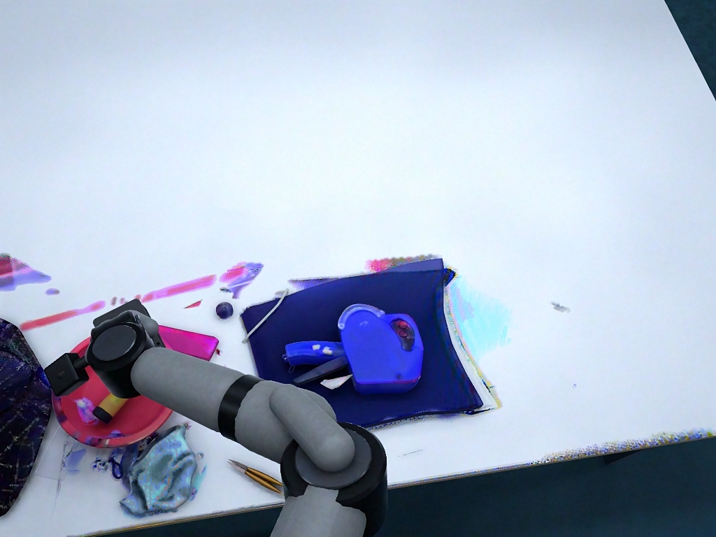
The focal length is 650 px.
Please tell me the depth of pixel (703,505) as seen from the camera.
approx. 69.5 inches
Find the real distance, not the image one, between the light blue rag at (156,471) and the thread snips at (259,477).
approx. 5.8 inches
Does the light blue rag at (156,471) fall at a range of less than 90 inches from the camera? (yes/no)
yes
